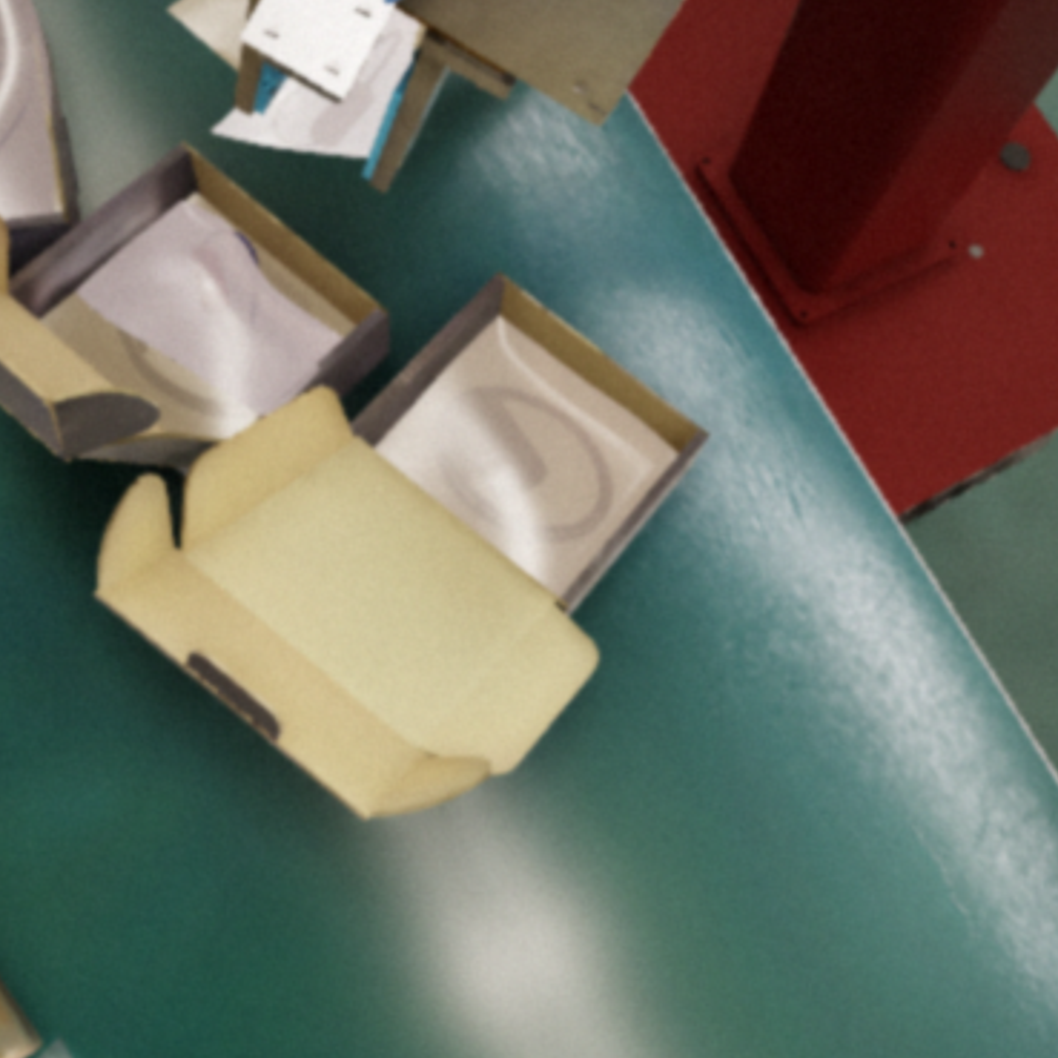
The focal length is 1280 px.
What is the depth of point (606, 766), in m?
0.474
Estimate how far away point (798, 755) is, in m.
0.490
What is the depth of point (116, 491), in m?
0.471
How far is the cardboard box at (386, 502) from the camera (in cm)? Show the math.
True span ≈ 13.6 cm
Endpoints: (275, 410), (592, 673)
Span in pixels = √((592 − 275)² + (673 − 410)²) = 412 px
Depth = focal length × true span ÷ span in pixels = 1280 × 13.6 ÷ 412 = 42.3 cm
